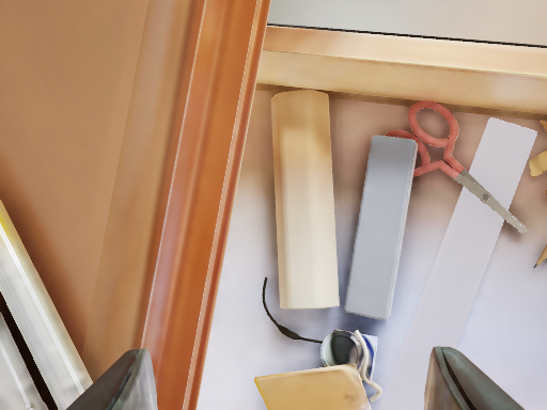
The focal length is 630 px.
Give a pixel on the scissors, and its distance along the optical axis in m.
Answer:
(469, 180), 0.363 m

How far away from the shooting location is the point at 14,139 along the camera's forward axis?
0.498ft

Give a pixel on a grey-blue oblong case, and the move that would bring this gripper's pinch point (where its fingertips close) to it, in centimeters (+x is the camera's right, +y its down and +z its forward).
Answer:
[389,177], offset (6.5, -4.4, 26.4)

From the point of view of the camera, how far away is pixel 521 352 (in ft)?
1.165

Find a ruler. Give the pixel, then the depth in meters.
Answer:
(464, 265), 0.364 meters

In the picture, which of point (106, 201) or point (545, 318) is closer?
point (106, 201)

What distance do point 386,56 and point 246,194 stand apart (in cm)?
13.5

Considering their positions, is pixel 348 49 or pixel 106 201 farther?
pixel 348 49

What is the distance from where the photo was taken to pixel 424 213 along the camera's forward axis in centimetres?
37.5

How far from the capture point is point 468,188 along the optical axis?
363 mm

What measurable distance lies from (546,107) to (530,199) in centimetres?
5.2

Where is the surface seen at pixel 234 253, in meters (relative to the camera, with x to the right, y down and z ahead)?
(-0.025, 0.031, 0.403)

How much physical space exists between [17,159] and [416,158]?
0.271m

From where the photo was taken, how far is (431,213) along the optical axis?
0.374 metres

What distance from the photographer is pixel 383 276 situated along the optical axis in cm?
36.2

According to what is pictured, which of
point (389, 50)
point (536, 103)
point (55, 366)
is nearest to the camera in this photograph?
point (55, 366)

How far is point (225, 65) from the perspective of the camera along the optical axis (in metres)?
0.177

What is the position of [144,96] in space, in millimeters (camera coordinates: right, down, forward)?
(-30, -25, 145)

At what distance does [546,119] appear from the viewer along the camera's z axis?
0.363 metres

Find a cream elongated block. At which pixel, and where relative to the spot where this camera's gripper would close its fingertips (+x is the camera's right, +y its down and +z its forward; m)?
(300, 166), offset (0.014, -0.051, 0.263)
